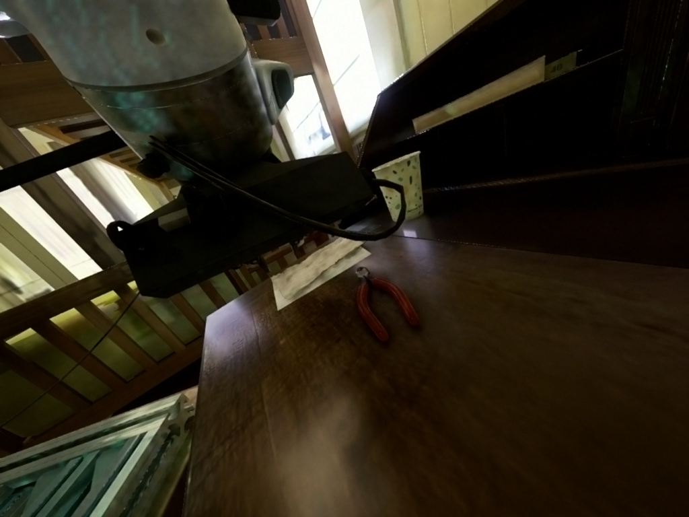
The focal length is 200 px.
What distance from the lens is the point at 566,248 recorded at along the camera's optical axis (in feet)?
0.60

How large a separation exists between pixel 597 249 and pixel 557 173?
9.11 inches

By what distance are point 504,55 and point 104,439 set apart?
0.96m

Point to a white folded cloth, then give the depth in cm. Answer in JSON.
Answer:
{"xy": [321, 266], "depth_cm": 33.6}

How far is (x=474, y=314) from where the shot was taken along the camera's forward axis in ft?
0.53

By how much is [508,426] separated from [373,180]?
165mm

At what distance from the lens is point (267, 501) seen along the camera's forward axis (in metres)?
0.11

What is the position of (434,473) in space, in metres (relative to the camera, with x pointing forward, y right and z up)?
(0.098, 0.044, -0.105)

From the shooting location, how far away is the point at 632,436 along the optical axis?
0.279ft

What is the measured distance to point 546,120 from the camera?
41.9 centimetres

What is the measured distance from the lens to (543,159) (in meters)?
0.40

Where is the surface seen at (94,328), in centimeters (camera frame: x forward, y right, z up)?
(68.9, -85.8, -23.9)

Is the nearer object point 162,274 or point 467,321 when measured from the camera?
point 162,274

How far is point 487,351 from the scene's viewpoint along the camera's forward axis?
0.14 meters

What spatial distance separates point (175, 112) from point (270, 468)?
0.21 metres

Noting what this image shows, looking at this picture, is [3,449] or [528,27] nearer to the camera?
[528,27]

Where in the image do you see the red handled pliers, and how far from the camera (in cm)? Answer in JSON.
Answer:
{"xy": [381, 332], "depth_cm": 17.1}

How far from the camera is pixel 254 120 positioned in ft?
0.40

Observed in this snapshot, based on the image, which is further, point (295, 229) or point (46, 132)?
point (46, 132)
